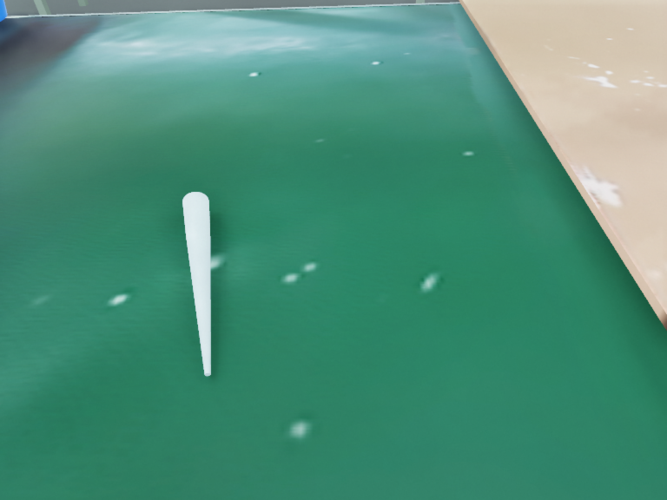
Q1. Who's closer to the camera, the point at (539, 30) or the point at (653, 201)?
A1. the point at (653, 201)

Q2. How much more depth does the point at (612, 93) have than the point at (630, 183)?
A2. 1.9in

Q3. How far does the point at (491, 34) lie from the point of view of this shot?
A3. 10.2in

Q4. Please estimate how far the point at (554, 76) lies from the point at (630, 183).
A4. 3.4in

Q5. Please tell me the depth of the point at (554, 76) as seen from the camera.
A5. 8.5in

Q6. What's the depth to the point at (631, 215)?
A6. 5.5in

